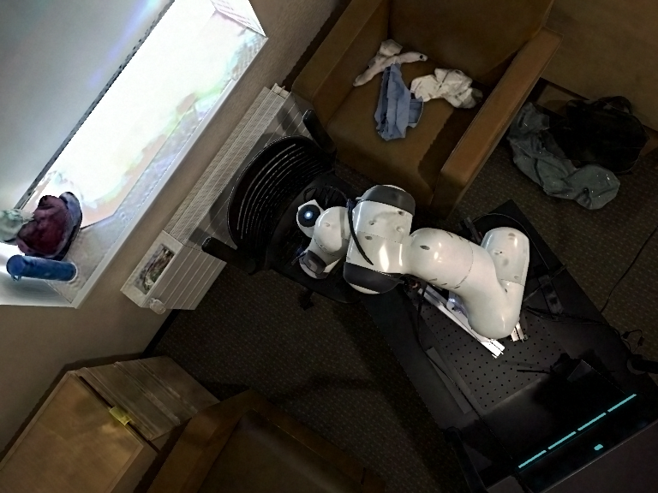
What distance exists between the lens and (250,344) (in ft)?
7.058

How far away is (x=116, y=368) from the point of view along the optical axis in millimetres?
1698

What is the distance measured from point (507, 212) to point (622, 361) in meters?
0.551

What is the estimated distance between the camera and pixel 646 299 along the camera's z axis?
1.902 m

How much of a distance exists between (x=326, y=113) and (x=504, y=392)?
1268 millimetres

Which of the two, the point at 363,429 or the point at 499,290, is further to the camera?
the point at 363,429

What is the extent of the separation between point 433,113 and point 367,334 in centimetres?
109.1

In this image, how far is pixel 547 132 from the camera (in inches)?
77.99

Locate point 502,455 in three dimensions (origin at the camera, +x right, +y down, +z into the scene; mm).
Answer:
(520, 628, 1227)

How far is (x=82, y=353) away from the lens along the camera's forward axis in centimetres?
170.5

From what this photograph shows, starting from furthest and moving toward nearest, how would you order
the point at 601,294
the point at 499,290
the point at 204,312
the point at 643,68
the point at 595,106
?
the point at 204,312 > the point at 601,294 > the point at 595,106 > the point at 643,68 > the point at 499,290

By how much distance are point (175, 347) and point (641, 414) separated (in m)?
2.008

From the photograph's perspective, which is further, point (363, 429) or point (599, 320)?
point (363, 429)

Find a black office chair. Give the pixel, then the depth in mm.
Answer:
(218, 248), 1353 mm

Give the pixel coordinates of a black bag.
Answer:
(605, 146)

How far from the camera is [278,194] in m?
1.541

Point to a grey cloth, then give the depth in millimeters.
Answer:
(585, 182), 1958 millimeters

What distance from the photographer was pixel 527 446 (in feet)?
4.004

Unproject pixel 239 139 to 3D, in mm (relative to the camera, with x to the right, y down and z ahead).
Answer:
(-372, -443, 1699)

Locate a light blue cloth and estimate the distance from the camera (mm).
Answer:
(404, 113), 1678 mm

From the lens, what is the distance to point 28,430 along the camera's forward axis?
1492 millimetres
